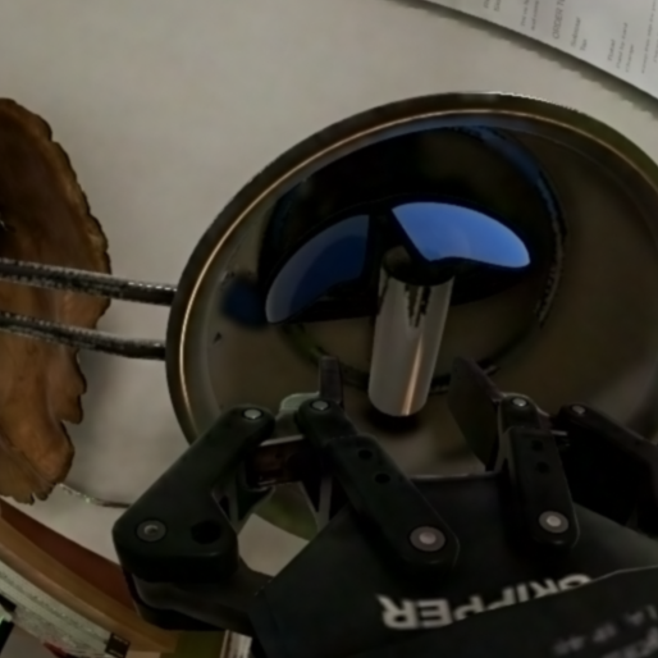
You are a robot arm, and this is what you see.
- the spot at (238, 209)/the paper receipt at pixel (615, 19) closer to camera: the spot at (238, 209)
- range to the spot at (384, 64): 0.166 metres
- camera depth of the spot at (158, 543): 0.070 metres
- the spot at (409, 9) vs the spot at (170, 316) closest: the spot at (170, 316)
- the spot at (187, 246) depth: 0.215 metres
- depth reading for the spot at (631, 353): 0.147 metres
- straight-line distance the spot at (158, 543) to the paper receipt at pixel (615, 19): 0.253 metres
